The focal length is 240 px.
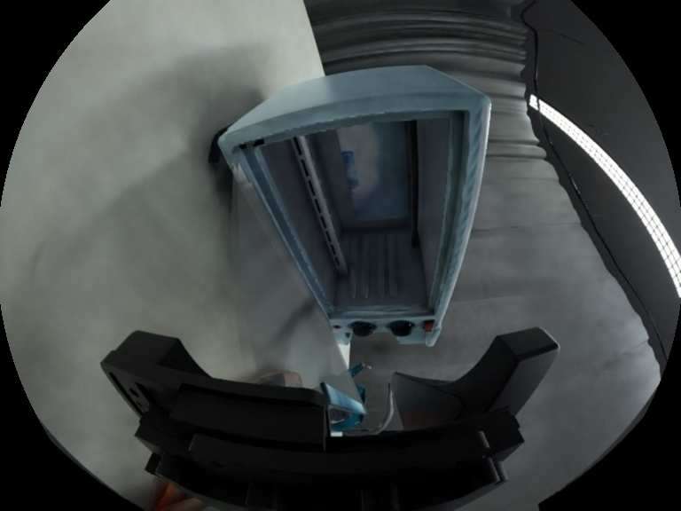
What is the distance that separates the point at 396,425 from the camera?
0.60m

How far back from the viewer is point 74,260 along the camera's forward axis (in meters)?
0.06

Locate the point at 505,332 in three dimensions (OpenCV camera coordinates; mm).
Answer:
(641, 298, 730)

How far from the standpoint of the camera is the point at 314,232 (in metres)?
0.27

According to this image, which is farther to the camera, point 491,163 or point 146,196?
point 491,163

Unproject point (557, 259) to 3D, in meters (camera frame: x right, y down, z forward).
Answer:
(1.154, 0.021, 0.888)

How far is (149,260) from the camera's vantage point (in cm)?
10.9

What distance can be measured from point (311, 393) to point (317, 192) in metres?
0.23

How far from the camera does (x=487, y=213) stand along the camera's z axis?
3.793 feet

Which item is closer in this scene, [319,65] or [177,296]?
[177,296]

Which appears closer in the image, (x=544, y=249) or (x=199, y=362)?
(x=199, y=362)

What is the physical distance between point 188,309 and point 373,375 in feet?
2.42

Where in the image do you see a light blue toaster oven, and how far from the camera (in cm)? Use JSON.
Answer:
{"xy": [331, 156], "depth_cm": 31.1}

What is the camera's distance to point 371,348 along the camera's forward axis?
842 millimetres

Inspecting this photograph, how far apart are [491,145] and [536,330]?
1849 millimetres

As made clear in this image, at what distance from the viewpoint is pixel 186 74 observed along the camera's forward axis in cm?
12.1

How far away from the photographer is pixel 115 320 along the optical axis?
0.08 m

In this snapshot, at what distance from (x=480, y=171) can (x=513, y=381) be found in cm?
13.4
